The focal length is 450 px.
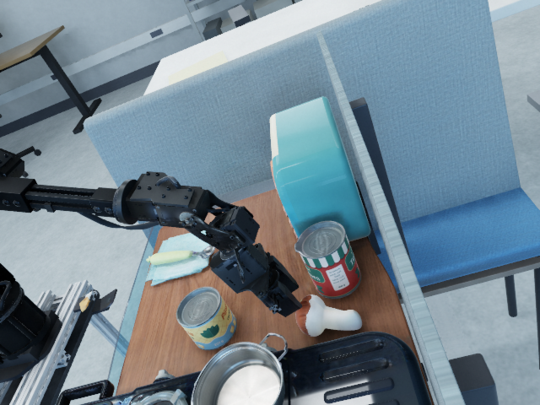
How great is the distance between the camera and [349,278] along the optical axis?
595 millimetres

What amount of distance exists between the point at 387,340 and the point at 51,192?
40.7cm

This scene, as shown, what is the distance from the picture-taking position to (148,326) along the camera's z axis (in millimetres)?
708

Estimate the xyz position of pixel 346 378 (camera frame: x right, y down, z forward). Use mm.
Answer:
(79, 181, 469)

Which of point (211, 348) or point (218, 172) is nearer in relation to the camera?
point (211, 348)

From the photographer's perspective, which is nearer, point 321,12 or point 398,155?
point 398,155

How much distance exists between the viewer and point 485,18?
78.7 centimetres

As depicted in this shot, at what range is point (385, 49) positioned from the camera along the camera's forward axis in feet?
2.68

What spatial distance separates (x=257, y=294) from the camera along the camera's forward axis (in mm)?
492

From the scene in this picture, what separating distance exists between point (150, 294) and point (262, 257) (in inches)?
12.62

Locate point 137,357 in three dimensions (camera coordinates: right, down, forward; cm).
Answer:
(-19.5, 22.7, 66.6)

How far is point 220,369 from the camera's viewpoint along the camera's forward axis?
1.645 ft

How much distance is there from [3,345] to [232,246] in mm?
475

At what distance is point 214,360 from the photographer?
19.57 inches

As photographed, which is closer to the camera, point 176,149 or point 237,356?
point 237,356

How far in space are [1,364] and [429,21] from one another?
0.92m

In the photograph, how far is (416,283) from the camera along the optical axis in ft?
0.90

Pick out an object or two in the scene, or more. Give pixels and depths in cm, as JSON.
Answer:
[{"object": "spoon", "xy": [180, 256], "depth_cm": 78.3}, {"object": "tomato can", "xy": [317, 240], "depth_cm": 59.7}, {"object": "silver metal container", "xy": [251, 378], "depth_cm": 49.3}, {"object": "light teal cloth", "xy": [156, 271], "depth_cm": 79.6}]
